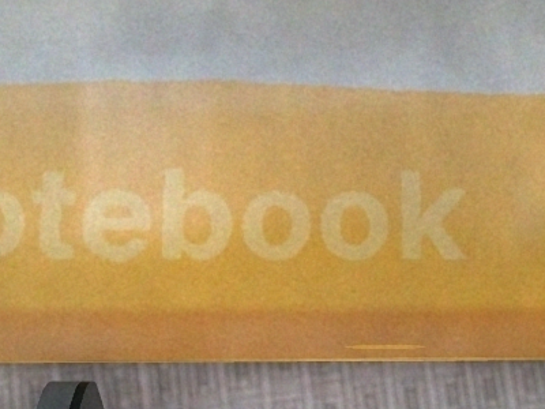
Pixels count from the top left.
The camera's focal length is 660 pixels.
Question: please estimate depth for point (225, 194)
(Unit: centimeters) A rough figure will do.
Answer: Approx. 13 cm.

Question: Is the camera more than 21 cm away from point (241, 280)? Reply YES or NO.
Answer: NO.

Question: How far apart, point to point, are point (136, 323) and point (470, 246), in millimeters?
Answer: Approx. 64 mm.

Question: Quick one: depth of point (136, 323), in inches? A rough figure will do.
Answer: Approx. 5 in.

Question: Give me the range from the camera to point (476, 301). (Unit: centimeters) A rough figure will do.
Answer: Approx. 12 cm.

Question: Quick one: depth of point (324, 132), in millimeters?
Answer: Approx. 127 mm.

